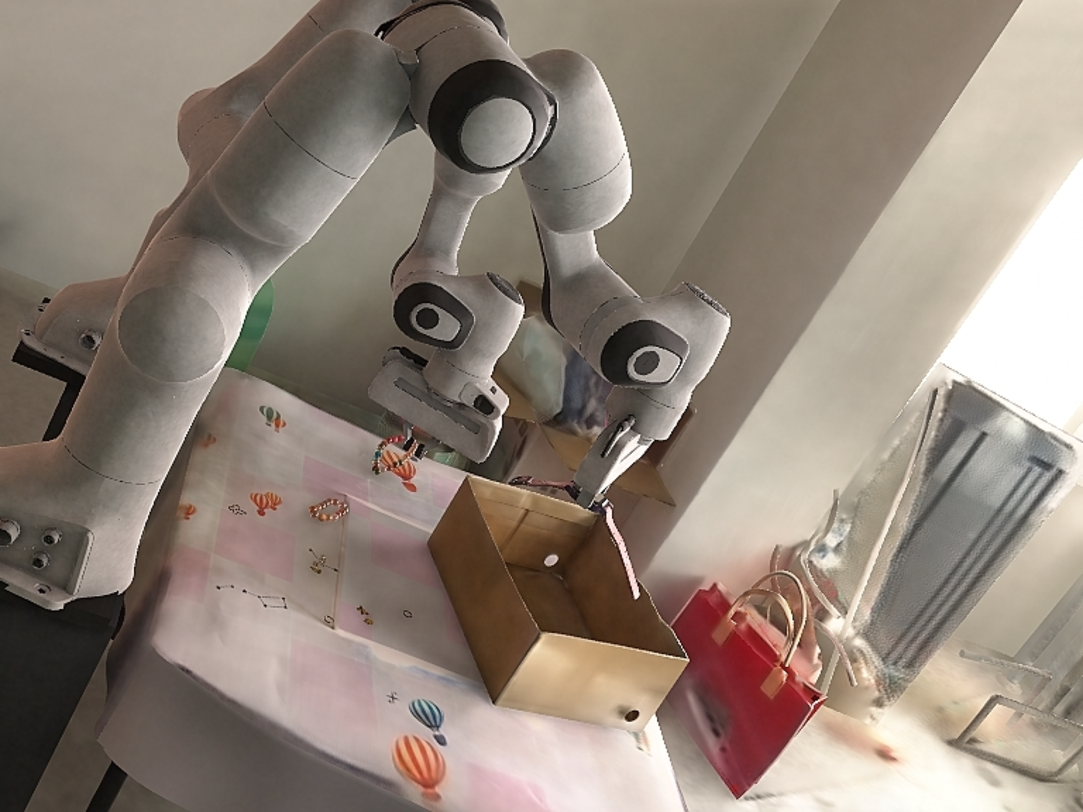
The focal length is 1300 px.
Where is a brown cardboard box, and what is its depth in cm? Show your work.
Pixel: (626, 670)
Opposite edges: (465, 476), (621, 730)
Span in the image = √((621 − 465)² + (730 − 476)²) = 298 px
True span ≈ 38.6 cm
Depth = focal length × true span / span in the image = 1300 × 38.6 / 298 = 168.4 cm
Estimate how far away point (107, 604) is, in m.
1.326
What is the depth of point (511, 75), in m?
1.131
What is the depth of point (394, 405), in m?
1.905
